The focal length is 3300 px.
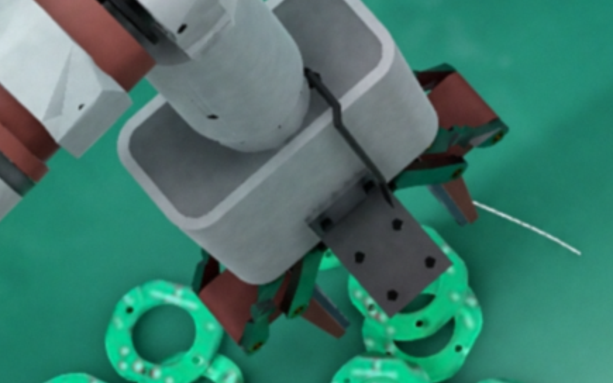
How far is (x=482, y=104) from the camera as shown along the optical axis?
111.4 cm

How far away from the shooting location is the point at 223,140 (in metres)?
0.971

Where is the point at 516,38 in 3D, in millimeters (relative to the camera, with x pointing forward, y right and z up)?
(1224, 78, 57)

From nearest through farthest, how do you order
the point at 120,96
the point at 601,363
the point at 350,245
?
the point at 120,96 < the point at 350,245 < the point at 601,363

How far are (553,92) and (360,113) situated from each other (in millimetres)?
228

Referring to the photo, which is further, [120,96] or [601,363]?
[601,363]

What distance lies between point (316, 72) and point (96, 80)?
14.9 centimetres

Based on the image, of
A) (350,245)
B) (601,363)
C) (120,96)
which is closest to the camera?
(120,96)

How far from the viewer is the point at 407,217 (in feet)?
3.452

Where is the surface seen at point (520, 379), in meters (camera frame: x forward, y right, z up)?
(1.189, 0.077, -0.068)

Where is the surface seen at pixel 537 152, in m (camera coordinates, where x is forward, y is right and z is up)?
(1.211, 0.085, 0.014)

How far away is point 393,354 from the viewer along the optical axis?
119.9 centimetres

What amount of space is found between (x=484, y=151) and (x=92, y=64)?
37.8cm

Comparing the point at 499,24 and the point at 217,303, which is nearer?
the point at 217,303

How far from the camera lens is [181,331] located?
122.3 cm

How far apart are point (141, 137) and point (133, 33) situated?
0.329 feet

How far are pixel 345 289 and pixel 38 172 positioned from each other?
356mm

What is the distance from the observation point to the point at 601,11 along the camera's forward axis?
1.220 metres

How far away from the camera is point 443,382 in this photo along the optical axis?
1.195m

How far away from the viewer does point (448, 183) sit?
113.2cm

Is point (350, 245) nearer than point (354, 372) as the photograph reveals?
Yes

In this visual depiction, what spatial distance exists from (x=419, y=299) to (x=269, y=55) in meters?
0.284

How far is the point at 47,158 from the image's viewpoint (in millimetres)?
876
